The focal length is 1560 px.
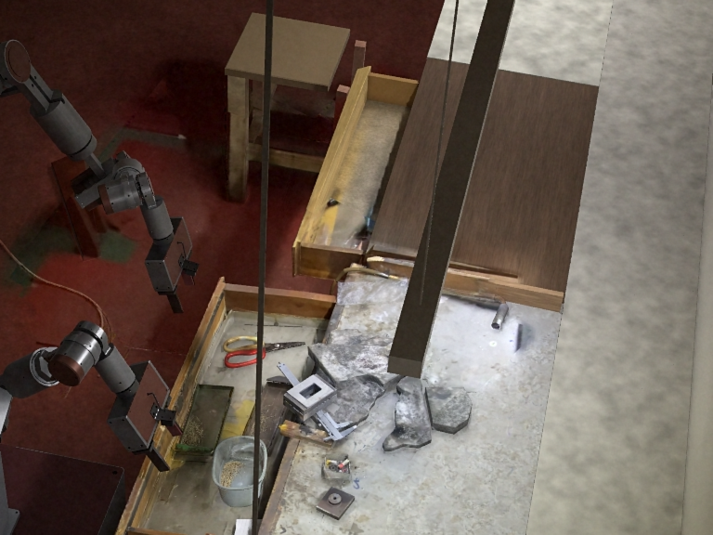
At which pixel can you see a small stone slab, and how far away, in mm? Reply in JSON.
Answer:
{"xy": [445, 416], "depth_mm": 3230}

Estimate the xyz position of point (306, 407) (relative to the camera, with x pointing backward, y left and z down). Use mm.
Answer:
(-3185, 102, 286)

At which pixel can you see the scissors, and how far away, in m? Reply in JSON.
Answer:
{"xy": [245, 348], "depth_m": 3.556}

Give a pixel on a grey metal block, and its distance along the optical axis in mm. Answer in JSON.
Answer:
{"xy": [317, 402], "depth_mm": 3203}

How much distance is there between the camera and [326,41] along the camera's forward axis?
16.383 feet

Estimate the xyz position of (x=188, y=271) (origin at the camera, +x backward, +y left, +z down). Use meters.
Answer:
(-3.363, 0.362, 0.009)

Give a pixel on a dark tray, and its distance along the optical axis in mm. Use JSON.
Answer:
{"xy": [211, 404], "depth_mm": 3435}

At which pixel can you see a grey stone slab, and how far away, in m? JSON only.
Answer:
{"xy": [356, 410], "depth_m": 3.240}

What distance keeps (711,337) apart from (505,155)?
0.926 m

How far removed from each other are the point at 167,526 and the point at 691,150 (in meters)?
1.699

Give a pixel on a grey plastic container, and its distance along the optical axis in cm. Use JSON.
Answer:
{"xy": [243, 452], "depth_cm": 329.8}

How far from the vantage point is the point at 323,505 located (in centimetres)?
304.5

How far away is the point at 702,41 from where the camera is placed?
4374 mm

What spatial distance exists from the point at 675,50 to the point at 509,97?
55.0cm

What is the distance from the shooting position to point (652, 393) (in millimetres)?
3340

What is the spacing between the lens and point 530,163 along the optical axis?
3909 millimetres

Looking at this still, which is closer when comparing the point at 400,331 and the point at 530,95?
the point at 400,331

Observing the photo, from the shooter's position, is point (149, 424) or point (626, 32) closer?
point (149, 424)

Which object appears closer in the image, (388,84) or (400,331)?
(400,331)

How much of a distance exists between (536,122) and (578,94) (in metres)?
0.184

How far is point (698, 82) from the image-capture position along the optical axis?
4.223 m

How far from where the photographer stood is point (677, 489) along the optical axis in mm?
3145

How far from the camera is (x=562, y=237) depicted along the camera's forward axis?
3703 millimetres
